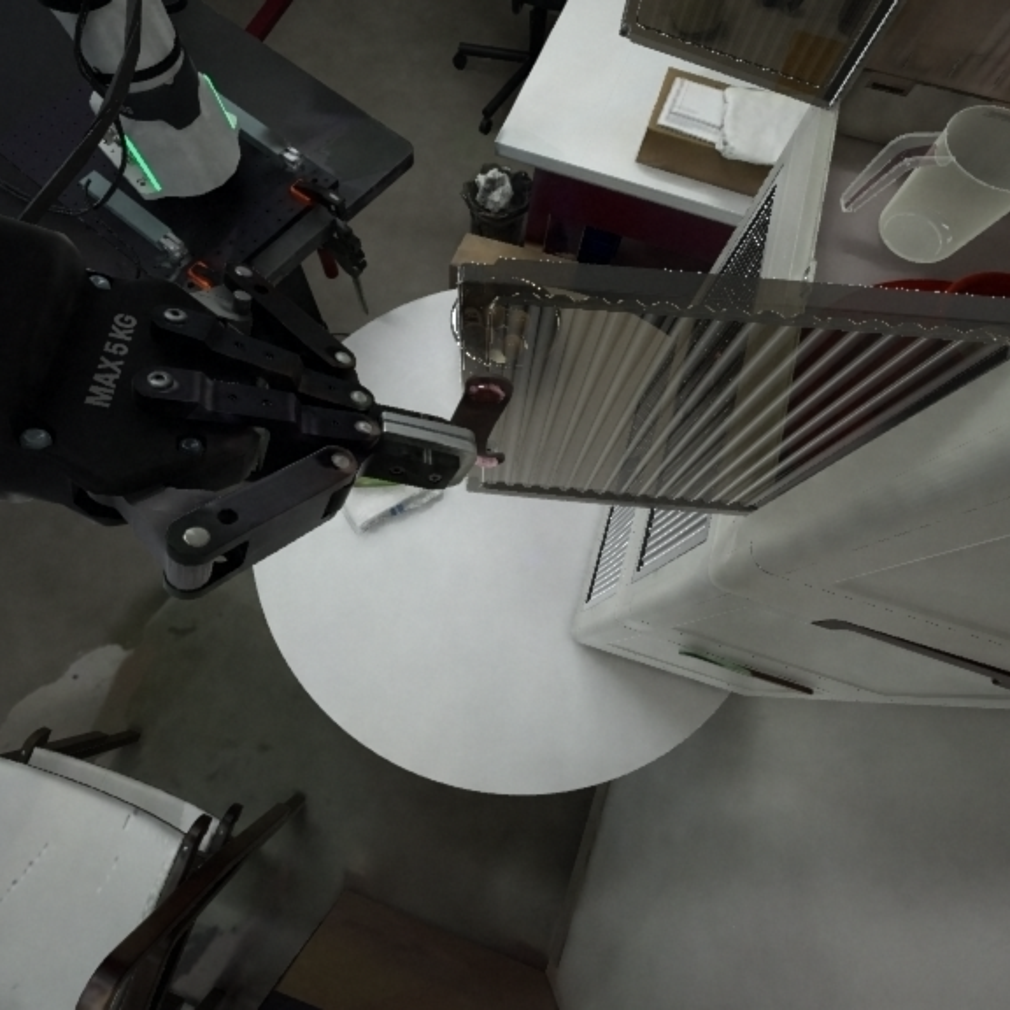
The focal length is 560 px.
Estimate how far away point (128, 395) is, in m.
0.151
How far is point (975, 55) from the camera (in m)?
0.444
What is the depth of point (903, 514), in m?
0.225
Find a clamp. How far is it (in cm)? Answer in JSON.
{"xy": [342, 248], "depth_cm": 91.6}
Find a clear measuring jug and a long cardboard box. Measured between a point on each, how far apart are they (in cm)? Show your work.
Clear measuring jug: at (961, 193), depth ≈ 40.7 cm
Long cardboard box: at (681, 149), depth ≈ 113.7 cm
Offset across the image ≈ 50.2 cm
Depth offset = 113.7 - 40.7 = 73.0 cm
Total distance = √(offset across the image² + depth offset²) = √(50.2² + 73.0²) = 88.6 cm
